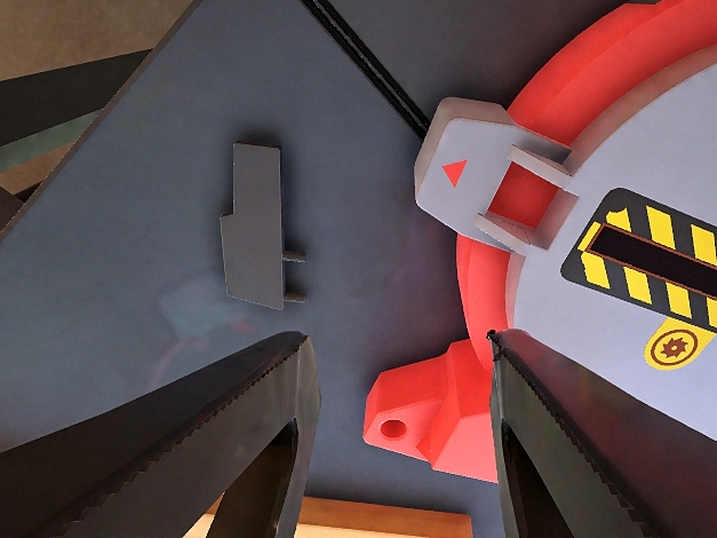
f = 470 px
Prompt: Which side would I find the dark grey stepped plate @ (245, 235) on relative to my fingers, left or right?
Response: Should be left.

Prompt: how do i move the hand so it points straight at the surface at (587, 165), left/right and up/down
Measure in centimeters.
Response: 4.5 centimeters right and 1.7 centimeters up.

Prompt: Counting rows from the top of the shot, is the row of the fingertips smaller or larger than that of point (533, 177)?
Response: The row number is larger for the fingertips.

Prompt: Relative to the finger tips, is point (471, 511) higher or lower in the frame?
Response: In the frame, point (471, 511) appears lower than the finger tips.

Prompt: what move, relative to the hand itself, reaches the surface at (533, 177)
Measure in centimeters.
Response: 3.5 centimeters right, 1.0 centimeters up and 7.7 centimeters forward.

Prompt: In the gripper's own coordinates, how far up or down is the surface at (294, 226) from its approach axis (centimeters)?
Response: Shift 1.5 centimeters down.

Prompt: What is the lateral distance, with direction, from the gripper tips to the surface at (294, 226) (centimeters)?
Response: 4.6 centimeters left.

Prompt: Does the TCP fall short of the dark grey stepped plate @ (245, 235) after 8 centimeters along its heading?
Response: yes

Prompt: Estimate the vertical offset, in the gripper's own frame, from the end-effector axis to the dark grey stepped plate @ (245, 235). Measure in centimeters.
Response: Go 1.7 centimeters down.

